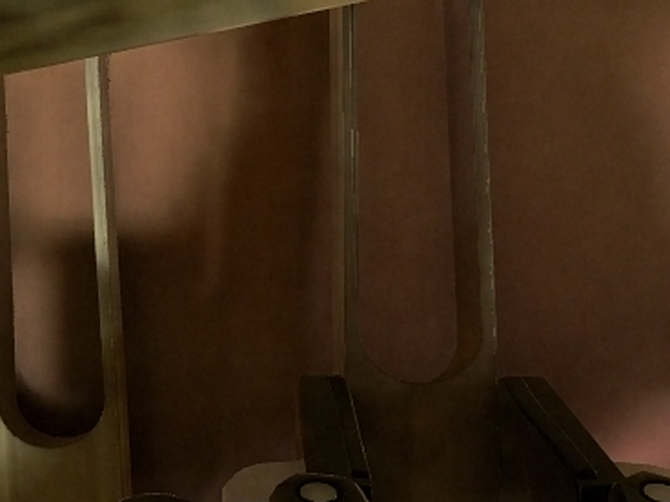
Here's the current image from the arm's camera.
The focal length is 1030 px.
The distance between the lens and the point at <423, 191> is 21.3 centimeters.
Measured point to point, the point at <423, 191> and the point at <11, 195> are 8.4 centimeters apart.
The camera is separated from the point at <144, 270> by 20.6 centimeters.
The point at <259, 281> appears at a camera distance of 20.8 centimeters.
